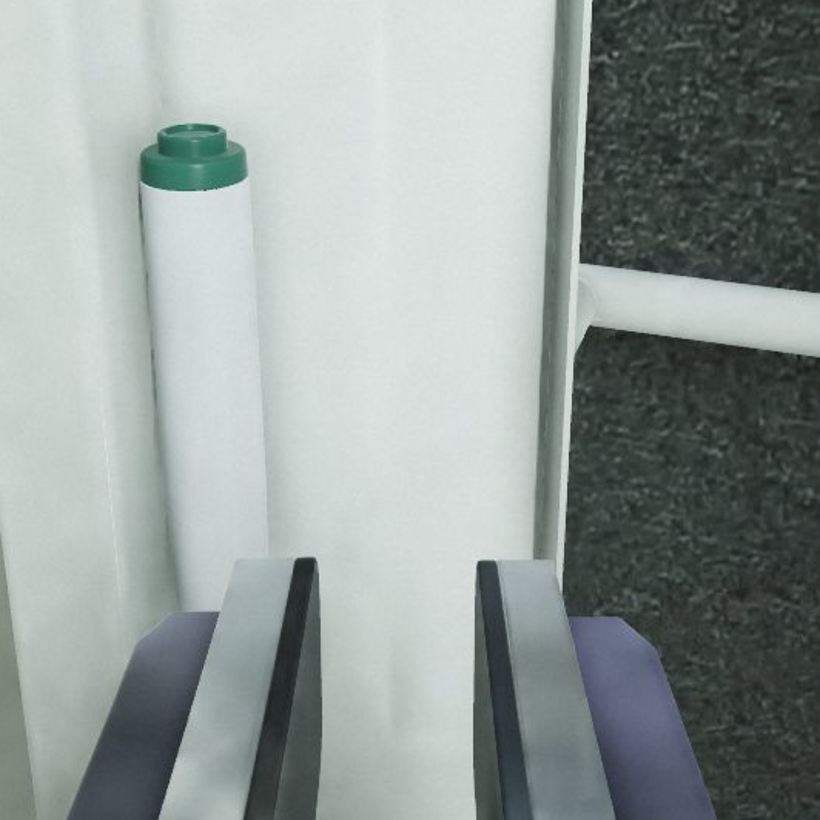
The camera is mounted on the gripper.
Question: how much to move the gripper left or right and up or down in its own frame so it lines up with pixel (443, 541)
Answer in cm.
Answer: Right 0.6 centimeters and down 5.2 centimeters.

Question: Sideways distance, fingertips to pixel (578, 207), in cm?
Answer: Right 2.6 centimeters.

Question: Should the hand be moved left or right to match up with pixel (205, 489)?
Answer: Left.

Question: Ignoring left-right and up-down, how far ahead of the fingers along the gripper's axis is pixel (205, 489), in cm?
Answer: 11.3 centimeters.

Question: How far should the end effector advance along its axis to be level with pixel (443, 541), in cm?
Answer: 11.9 centimeters.

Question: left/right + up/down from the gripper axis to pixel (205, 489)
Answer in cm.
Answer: Left 3.6 centimeters and down 3.8 centimeters.

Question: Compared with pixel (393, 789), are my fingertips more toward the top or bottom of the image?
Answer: Top.

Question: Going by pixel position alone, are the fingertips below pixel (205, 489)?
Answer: Yes.

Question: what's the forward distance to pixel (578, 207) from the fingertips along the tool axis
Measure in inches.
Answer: 3.9 inches.

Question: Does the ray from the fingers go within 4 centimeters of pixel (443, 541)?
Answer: No.

